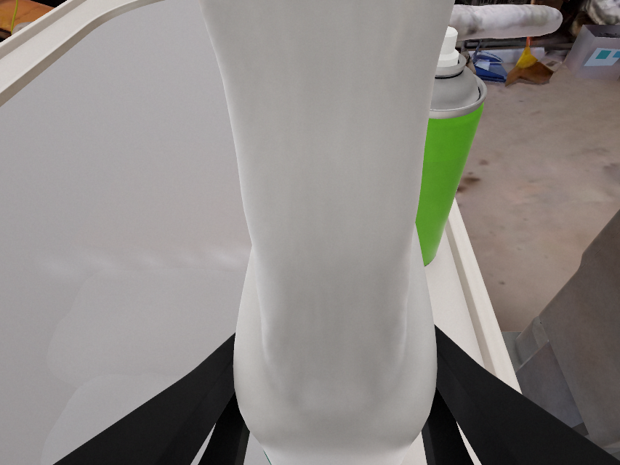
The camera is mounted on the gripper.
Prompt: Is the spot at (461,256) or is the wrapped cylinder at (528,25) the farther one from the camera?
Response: I think the wrapped cylinder at (528,25).

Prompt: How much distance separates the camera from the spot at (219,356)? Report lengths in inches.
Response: Approximately 3.4in.

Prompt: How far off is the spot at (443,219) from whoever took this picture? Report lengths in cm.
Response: It's roughly 26.9cm from the lens.

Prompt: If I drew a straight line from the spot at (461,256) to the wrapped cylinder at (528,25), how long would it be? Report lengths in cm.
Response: About 78.1cm, straight-line.

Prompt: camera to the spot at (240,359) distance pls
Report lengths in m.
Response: Roughly 0.078m.

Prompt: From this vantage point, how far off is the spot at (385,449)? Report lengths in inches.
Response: Approximately 2.7in.

